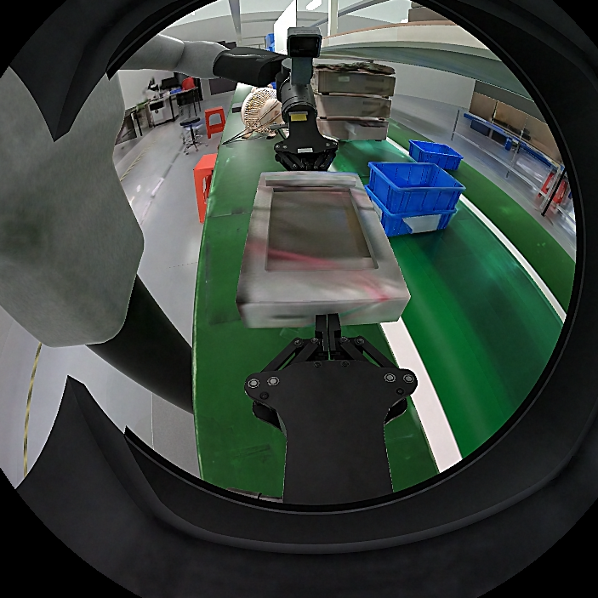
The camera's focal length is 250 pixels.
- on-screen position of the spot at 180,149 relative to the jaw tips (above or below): above
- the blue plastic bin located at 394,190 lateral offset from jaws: 6 in to the right
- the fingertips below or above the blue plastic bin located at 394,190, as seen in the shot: below
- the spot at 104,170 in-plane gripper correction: 9 in to the left; 5 in up
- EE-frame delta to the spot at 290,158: 2 in to the left; 4 in up; 8 in forward
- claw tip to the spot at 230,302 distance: 11 in
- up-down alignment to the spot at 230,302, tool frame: 5 in down
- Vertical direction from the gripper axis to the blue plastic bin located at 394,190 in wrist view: up
